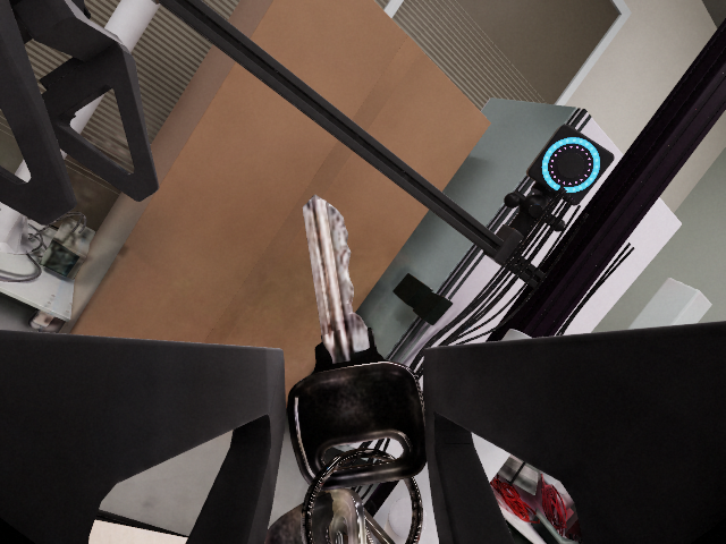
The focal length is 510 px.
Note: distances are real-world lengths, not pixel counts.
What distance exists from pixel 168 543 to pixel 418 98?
141.3cm

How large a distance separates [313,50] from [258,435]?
4.702 feet

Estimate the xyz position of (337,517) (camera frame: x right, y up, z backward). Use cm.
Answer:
(-0.4, -4.3, -8.8)

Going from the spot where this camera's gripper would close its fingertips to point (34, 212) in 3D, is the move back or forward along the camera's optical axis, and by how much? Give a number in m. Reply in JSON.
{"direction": "forward", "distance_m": 0.090}

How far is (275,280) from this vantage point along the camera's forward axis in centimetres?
159.4

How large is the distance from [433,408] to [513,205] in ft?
3.453

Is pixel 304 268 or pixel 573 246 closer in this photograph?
pixel 573 246

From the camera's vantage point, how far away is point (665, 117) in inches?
42.98

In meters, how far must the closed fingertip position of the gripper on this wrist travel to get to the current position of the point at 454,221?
0.943

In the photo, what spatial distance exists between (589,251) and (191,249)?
103.7cm

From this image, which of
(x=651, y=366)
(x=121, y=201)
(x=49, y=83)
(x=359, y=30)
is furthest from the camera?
(x=121, y=201)

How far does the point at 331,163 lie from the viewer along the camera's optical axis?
1513mm

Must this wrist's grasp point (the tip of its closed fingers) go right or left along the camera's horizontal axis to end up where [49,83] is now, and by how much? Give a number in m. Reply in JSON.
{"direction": "left", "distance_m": 0.165}

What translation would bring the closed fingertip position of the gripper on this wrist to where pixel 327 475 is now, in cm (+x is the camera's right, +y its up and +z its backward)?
(-0.4, -1.4, 0.5)

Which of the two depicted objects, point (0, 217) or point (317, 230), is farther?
point (0, 217)

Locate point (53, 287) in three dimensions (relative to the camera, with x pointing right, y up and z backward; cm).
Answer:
(-95.4, -4.7, -157.0)

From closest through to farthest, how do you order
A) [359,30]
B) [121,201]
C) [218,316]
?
[359,30], [218,316], [121,201]

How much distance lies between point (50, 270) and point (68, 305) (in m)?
0.201

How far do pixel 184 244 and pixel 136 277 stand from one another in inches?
6.21

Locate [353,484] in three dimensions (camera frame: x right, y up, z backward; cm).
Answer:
(-0.2, -3.7, -8.8)

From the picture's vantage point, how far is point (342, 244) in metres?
0.095

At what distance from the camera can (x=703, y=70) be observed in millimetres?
1071

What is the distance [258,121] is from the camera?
1.381 meters

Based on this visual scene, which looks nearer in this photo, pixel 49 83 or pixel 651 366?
pixel 651 366

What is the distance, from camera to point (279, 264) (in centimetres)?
157.8

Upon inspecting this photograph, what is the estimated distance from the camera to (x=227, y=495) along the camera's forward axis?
7.0 cm

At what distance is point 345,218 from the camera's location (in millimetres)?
1606
